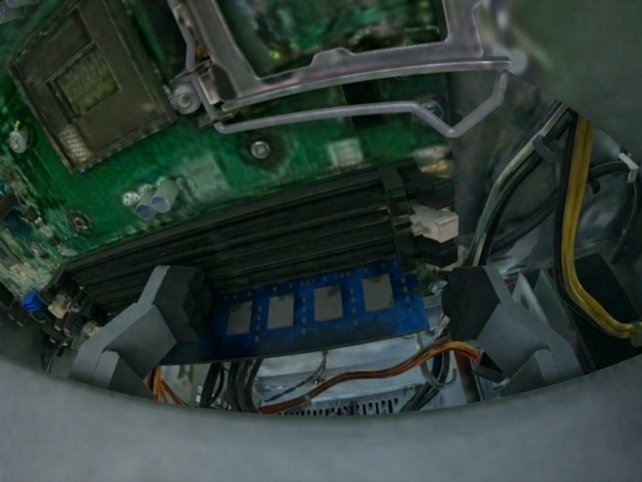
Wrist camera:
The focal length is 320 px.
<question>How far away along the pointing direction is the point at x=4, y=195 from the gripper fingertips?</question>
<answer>0.006m.</answer>
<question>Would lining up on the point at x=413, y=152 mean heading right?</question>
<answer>Yes.</answer>
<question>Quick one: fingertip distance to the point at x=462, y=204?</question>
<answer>0.055m.</answer>
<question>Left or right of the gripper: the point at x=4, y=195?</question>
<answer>Left.</answer>
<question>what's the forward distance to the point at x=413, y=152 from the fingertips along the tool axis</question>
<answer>0.010m.</answer>
